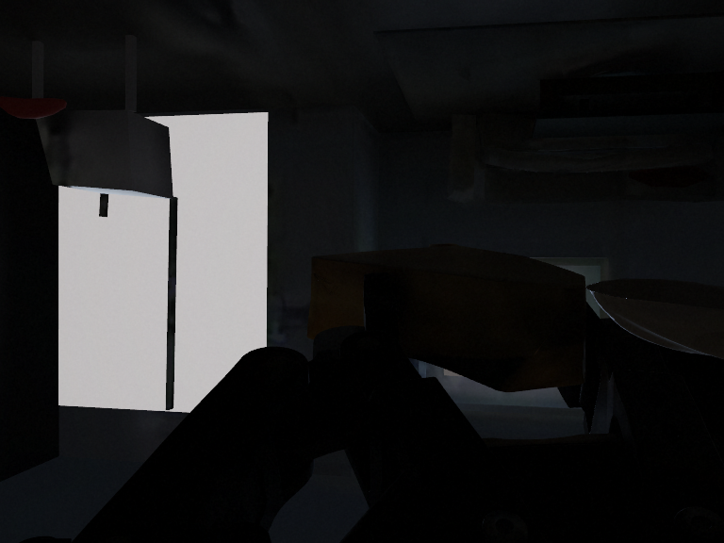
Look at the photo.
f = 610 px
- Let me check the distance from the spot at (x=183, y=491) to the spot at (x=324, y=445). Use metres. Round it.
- 0.04 m.
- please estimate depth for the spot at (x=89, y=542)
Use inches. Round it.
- 3 in.
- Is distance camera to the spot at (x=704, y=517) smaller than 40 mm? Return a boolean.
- False
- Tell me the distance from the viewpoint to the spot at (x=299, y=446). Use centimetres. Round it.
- 12 cm.
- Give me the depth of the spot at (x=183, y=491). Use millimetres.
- 88 mm.
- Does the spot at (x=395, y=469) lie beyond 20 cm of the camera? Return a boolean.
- False
